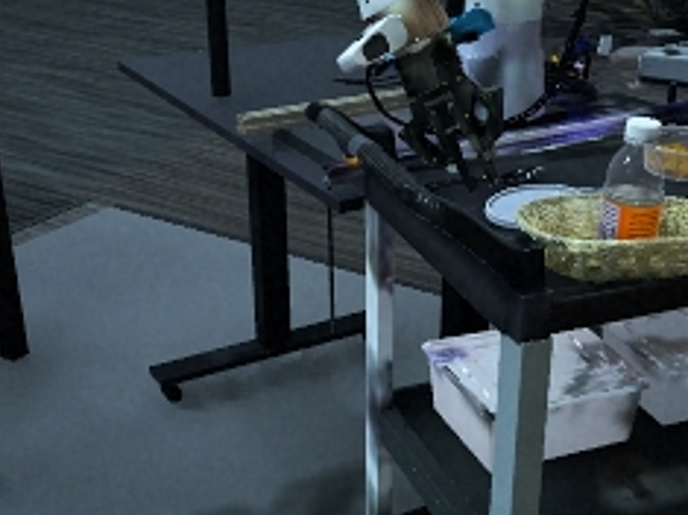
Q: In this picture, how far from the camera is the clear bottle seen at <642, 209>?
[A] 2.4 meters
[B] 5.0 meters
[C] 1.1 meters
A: [C] 1.1 meters
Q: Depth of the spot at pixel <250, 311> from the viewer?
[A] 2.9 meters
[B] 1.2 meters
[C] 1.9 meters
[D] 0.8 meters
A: [A] 2.9 meters
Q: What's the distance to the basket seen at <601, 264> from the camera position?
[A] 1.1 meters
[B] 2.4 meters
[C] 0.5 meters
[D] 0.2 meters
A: [A] 1.1 meters
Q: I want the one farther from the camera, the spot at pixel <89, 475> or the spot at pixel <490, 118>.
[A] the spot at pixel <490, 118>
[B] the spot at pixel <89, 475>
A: [B] the spot at pixel <89, 475>
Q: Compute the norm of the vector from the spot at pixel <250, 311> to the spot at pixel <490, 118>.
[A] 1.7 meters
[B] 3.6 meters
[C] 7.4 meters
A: [A] 1.7 meters
